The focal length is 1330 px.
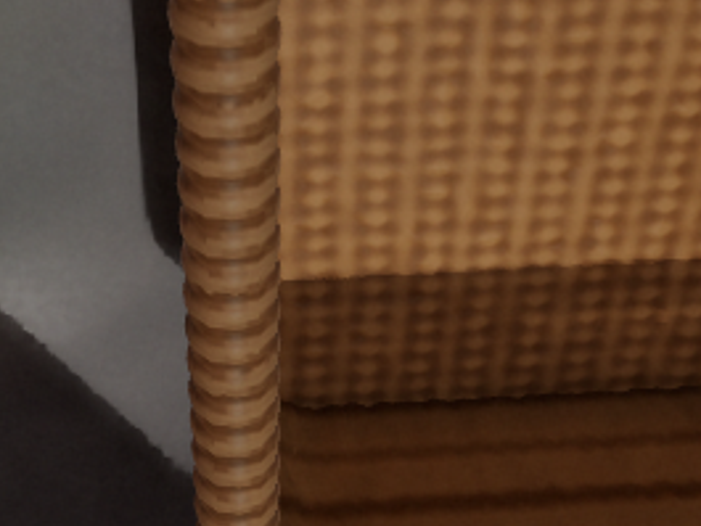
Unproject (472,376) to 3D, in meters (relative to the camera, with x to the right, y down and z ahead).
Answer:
(0.031, 0.029, 0.343)

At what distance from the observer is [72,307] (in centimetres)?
32.2

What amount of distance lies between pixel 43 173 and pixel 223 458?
0.441 ft

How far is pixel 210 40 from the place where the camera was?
0.463 feet

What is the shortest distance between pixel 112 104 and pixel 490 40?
0.272 feet

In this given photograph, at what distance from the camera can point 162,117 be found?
11.48 inches

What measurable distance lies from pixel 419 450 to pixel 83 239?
9.8 centimetres

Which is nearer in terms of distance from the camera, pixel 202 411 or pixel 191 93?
pixel 191 93

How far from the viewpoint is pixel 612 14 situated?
281 mm

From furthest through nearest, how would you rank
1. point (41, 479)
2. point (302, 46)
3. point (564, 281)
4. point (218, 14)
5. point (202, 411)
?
1. point (41, 479)
2. point (564, 281)
3. point (302, 46)
4. point (202, 411)
5. point (218, 14)

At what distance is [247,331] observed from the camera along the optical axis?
0.17 meters

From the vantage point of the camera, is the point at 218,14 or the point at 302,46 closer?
the point at 218,14

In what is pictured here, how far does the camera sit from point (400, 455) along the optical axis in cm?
33.2

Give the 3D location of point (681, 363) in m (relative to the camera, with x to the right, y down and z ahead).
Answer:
(0.085, 0.026, 0.349)

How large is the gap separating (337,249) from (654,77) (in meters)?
0.08

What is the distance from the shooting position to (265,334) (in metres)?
0.17

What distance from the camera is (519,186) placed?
1.005 ft

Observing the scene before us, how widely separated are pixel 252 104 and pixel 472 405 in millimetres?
209

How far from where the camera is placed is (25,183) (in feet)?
0.98

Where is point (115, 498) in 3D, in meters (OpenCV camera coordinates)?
(-0.065, 0.065, 0.366)

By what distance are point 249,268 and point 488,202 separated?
154 millimetres

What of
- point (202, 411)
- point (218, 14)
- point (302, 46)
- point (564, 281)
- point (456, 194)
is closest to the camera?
point (218, 14)

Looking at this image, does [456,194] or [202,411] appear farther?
[456,194]
